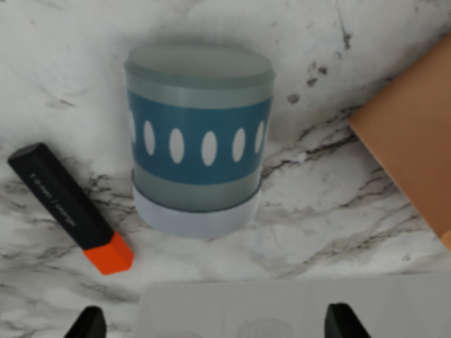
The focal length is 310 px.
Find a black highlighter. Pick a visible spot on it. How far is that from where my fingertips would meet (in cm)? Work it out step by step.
Where the fingertips would meet: at (213, 335), depth: about 11.1 cm
Black highlighter: at (40, 158), depth: about 17.1 cm
Ahead = object depth - fingertip depth = 17.1 - 11.1 = 6.0 cm
Right of the fingertips: about -9.7 cm
Down from the fingertips: about -6.9 cm
Straight-line distance = sqrt(ahead^2 + right^2 + down^2) = sqrt(6.0^2 + (-9.7)^2 + (-6.9)^2) = 13.3 cm
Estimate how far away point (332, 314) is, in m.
0.100
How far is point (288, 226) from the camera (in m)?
0.223
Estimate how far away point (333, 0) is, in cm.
13.9
